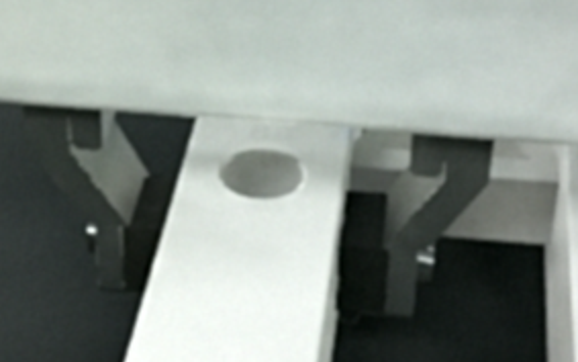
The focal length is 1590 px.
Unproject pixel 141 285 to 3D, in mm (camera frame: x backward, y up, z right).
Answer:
(-295, -19, -27)

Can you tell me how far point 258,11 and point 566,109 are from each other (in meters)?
0.051

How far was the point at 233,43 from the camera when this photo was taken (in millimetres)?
253

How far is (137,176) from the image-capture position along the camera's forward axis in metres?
0.298

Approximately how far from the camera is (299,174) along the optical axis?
296 millimetres

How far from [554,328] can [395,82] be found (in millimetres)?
63

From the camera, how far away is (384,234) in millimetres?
287

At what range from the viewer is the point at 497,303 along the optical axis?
317mm

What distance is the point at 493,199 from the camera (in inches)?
12.11

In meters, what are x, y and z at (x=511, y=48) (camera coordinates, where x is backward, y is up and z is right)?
(-0.248, 0.020, 0.034)

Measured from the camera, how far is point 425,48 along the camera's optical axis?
25.0 cm

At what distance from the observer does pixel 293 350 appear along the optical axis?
25.1 cm

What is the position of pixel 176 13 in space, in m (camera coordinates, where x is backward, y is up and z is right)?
(-0.251, 0.026, -0.018)

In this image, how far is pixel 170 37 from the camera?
0.831 ft

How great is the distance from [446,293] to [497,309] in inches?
0.43
